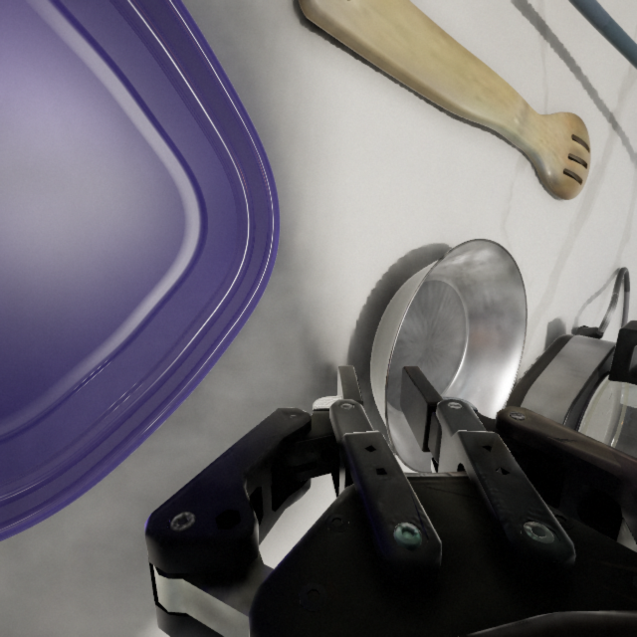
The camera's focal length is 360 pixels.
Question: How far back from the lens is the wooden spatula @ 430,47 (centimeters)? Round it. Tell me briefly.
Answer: 16 cm from the camera.

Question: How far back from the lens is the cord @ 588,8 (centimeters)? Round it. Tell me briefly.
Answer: 20 cm from the camera.

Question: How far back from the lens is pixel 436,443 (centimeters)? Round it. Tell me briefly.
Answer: 13 cm from the camera.

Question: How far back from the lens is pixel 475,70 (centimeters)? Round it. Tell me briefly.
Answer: 18 cm from the camera.

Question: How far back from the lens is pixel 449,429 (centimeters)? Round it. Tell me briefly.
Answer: 11 cm from the camera.

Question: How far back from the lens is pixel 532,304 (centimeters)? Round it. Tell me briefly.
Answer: 30 cm from the camera.

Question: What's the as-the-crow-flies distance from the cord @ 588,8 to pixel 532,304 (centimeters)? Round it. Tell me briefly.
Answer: They're about 19 cm apart.

